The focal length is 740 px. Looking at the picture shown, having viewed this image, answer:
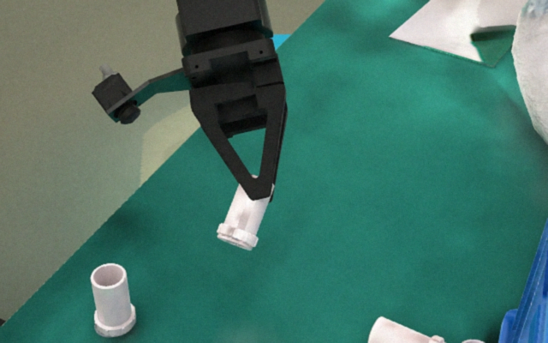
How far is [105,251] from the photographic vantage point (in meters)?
0.61

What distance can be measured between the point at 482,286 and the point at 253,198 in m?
0.21

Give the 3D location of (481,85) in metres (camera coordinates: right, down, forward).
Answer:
(0.235, -0.097, 0.833)

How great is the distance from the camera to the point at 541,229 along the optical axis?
2.107ft

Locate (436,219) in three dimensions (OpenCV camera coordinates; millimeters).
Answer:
(143, 43, 649)

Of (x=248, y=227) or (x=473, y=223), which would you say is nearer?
(x=248, y=227)

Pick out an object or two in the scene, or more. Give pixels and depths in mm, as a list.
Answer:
- white fitting (238, 225): 519 mm

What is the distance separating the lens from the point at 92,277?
51.4cm

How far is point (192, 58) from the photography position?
50.3cm

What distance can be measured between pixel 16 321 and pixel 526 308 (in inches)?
14.31

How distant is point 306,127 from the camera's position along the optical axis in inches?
29.90

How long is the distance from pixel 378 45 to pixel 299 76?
127mm

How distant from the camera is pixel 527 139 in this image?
0.75 meters

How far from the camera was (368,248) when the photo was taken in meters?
0.62

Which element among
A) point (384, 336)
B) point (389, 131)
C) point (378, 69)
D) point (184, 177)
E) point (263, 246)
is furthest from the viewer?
point (378, 69)

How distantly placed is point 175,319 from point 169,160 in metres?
0.20

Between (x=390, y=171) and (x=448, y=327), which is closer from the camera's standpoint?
(x=448, y=327)

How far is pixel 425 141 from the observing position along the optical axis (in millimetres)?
744
